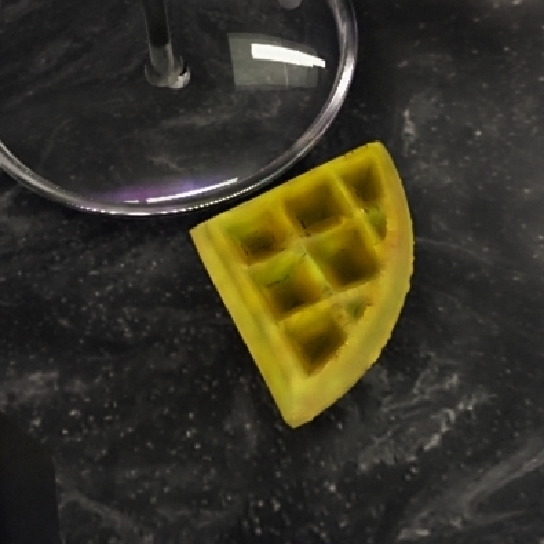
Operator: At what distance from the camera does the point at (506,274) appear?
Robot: ~0.35 m
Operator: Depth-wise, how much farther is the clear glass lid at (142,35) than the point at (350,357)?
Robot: ~0.06 m
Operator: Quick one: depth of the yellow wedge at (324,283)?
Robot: ~0.31 m
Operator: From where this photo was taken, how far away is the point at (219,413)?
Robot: ~0.33 m
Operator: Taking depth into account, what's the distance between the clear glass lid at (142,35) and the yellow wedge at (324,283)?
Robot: ~0.13 m
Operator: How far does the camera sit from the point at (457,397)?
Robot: ~0.33 m
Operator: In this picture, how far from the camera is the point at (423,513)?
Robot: ~0.32 m
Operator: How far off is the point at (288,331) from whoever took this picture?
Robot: ~0.31 m
